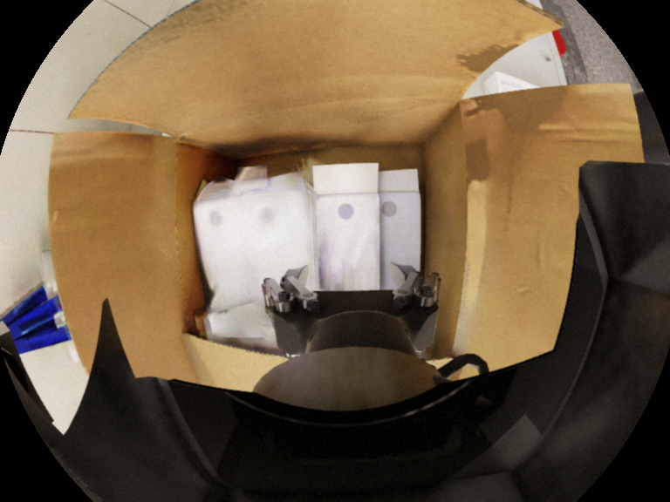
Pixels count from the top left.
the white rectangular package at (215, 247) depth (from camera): 26.8 cm
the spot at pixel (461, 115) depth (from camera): 16.2 cm
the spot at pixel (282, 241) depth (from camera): 25.5 cm
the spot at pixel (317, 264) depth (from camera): 28.0 cm
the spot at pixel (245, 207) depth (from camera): 25.5 cm
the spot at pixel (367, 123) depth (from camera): 23.5 cm
